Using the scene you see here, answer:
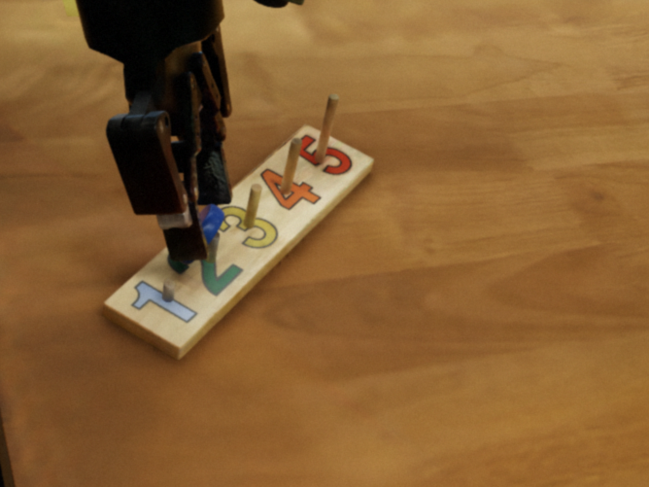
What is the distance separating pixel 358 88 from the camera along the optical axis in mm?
943

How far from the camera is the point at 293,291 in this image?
786 mm

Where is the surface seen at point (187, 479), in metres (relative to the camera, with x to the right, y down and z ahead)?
(-0.070, 0.121, 0.677)

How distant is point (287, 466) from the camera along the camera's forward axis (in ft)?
2.273

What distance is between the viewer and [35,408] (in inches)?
27.33

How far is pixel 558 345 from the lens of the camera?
31.04 inches

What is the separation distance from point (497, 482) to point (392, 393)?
0.257 feet

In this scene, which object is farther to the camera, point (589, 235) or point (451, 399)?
point (589, 235)

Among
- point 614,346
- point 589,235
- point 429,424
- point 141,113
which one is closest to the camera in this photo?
point 141,113

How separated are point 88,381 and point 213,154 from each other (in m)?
0.151

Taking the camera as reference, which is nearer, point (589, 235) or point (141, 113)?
point (141, 113)

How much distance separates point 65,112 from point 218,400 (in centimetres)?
25.7

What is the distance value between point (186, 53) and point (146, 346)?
6.42 inches

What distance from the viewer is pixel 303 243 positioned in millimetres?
818

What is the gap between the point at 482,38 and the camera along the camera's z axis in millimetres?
1015

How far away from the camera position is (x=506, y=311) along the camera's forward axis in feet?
2.633

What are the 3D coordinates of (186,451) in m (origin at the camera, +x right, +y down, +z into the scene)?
(-0.072, 0.108, 0.689)
